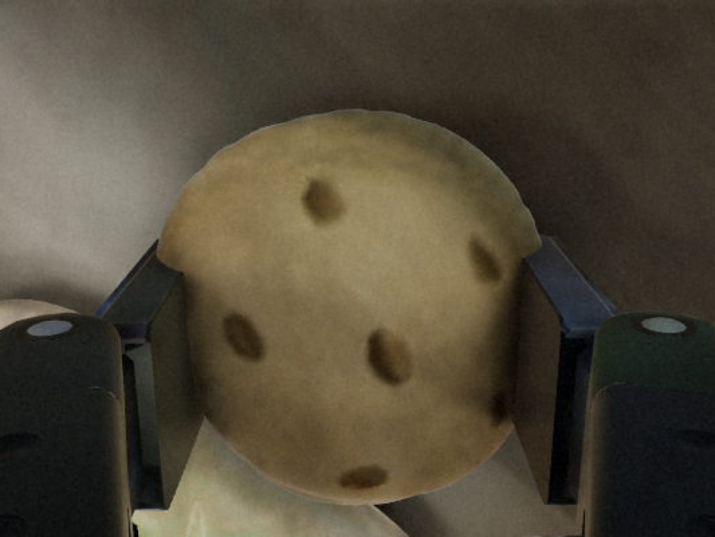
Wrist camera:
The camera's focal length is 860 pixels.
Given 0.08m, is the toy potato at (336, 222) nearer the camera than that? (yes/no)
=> No.
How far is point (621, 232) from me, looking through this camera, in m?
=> Roughly 0.141m.
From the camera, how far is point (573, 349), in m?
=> About 0.087m.
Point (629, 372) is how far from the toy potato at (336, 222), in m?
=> Looks like 0.041m.
